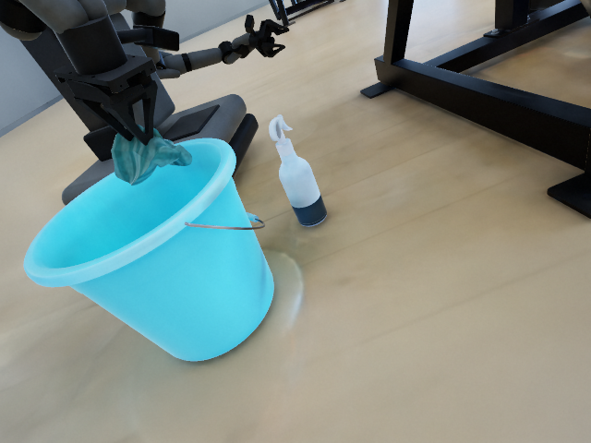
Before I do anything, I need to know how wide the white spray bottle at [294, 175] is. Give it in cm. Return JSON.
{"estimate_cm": 6.6}
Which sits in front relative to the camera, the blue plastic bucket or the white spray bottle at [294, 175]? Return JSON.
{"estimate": "blue plastic bucket"}
